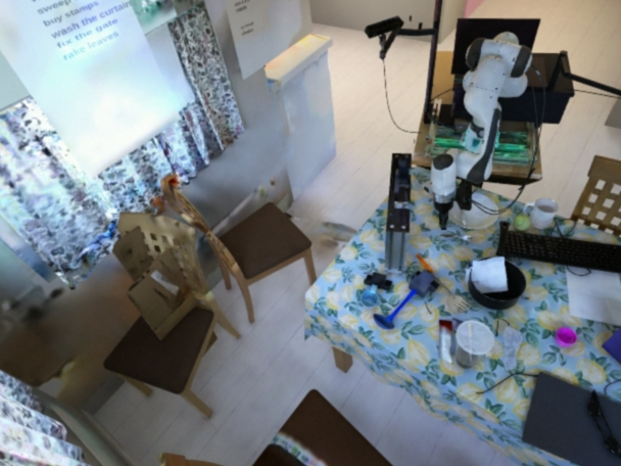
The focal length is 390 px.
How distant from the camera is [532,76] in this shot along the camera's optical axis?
195.7 cm

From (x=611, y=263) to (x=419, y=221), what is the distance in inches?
27.87

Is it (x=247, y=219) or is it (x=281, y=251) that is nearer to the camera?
(x=281, y=251)

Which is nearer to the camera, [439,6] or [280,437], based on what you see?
[280,437]

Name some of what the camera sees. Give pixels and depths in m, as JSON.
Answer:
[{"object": "chair", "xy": [186, 353], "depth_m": 1.792}, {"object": "black saucepan", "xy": [516, 292], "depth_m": 1.441}, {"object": "black keyboard", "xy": [599, 259], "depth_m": 1.462}, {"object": "dark closed laptop", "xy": [546, 420], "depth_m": 1.155}]

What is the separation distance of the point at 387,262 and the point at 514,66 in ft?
2.67

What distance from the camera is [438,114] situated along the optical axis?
85.66 inches

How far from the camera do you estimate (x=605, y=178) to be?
5.198 feet

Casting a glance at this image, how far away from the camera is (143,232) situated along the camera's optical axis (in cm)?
174.6

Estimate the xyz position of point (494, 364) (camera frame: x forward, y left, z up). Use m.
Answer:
(1.295, -0.606, -0.432)

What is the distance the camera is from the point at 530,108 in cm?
198.1

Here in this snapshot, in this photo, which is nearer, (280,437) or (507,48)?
(507,48)

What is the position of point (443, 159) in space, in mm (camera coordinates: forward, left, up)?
(1384, -469, 257)

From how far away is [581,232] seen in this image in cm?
158.3

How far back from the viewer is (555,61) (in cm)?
205.1

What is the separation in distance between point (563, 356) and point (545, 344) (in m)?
0.06

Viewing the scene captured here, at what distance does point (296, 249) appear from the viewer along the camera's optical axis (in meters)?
2.12

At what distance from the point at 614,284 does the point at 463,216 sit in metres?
0.58
